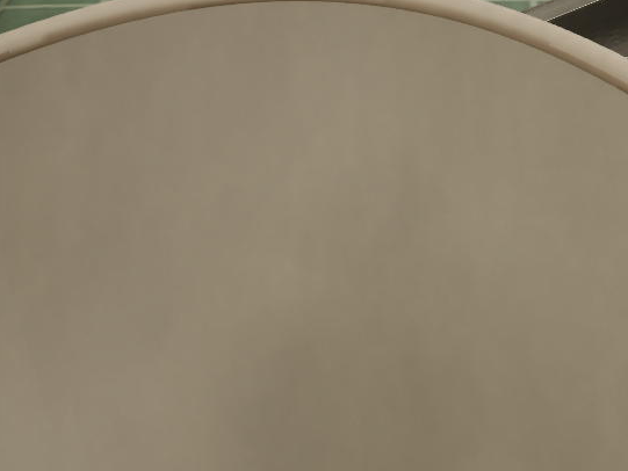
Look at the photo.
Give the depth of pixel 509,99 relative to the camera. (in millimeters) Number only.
90
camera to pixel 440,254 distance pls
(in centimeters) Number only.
10.1
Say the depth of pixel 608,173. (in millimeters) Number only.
85
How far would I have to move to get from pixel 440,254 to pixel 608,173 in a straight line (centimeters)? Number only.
2.0
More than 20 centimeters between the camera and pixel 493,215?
no
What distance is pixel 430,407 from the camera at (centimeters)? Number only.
11.0
